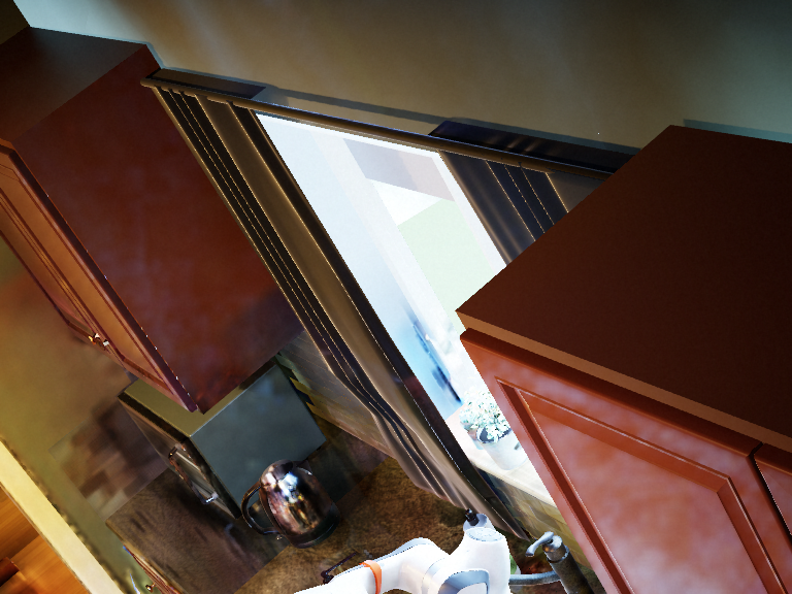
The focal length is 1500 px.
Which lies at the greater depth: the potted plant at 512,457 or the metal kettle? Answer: metal kettle
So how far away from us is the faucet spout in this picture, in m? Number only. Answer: 3.04
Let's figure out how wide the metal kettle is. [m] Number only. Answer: 0.21
